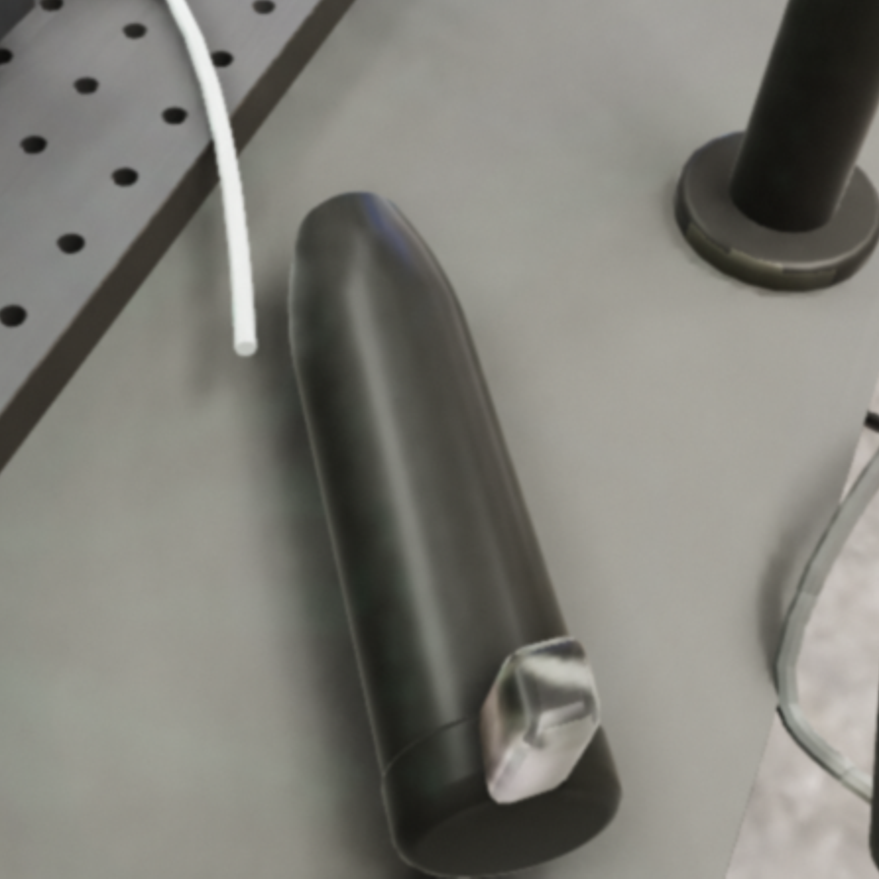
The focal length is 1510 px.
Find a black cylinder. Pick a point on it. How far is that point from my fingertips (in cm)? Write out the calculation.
Where the fingertips would meet: at (386, 697), depth ≈ 15.0 cm
Black cylinder: at (451, 612), depth ≈ 26.3 cm
Ahead = object depth − fingertip depth = 26.3 − 15.0 = 11.3 cm
Right of the fingertips ≈ 1.6 cm
Down from the fingertips ≈ 0.7 cm
Distance = √(ahead² + right² + down²) = √(11.3² + 1.6² + 0.7²) = 11.4 cm
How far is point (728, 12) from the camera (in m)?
0.441
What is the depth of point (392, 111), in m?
0.407
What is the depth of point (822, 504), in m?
0.330
